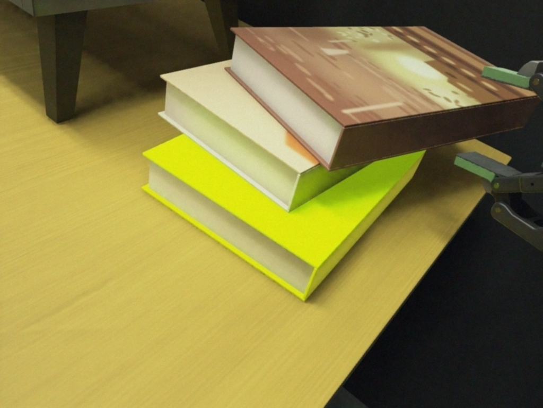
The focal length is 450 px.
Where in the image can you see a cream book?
[201, 105]

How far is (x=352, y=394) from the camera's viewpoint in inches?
43.37

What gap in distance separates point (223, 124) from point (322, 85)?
8.6 cm

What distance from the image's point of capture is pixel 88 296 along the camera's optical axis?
0.307 meters

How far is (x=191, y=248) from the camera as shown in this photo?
0.360 metres

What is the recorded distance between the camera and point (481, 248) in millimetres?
738

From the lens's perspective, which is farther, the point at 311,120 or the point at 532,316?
the point at 532,316

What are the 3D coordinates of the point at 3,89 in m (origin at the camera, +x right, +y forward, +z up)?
(-0.282, 0.476, 0.121)

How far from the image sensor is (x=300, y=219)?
13.89 inches

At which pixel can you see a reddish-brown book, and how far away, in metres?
(287, 71), 0.361 metres

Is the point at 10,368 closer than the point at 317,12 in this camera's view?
Yes

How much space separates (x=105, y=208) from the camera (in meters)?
0.374

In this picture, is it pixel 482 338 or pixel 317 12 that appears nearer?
pixel 317 12

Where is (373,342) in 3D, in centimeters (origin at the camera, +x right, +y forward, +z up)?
(7.5, 33.3, -10.2)

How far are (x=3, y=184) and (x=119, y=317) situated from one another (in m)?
0.167

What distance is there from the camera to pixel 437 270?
2.648 feet

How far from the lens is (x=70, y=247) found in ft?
1.101

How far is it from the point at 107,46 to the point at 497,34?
52.1 centimetres

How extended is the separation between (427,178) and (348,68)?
188 millimetres
